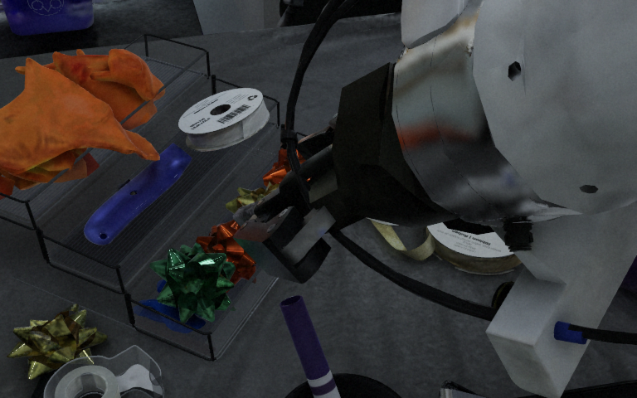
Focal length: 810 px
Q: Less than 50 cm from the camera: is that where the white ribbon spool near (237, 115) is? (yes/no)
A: no
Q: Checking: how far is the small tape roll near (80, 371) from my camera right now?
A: ~57.9 cm
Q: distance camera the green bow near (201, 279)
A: ~63.3 cm
